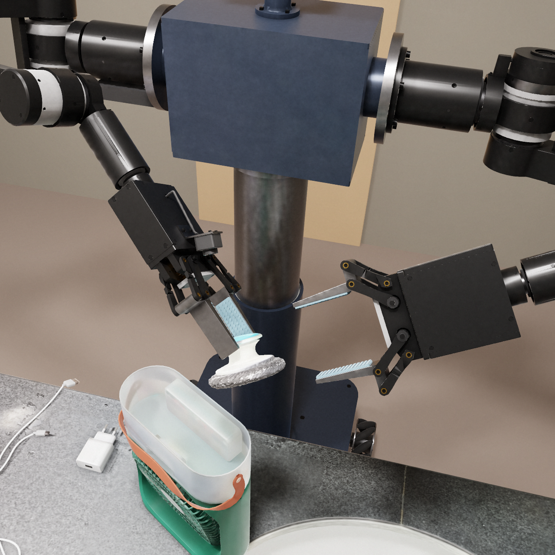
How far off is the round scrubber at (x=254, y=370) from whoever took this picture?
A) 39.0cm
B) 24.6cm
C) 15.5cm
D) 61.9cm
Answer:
D
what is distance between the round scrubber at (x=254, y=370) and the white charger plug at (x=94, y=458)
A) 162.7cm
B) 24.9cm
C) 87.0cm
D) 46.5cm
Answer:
D
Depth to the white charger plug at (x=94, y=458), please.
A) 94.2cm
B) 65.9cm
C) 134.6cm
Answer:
A
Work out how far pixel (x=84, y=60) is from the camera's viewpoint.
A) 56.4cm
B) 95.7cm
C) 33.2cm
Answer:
B
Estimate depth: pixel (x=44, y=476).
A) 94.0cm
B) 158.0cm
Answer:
A
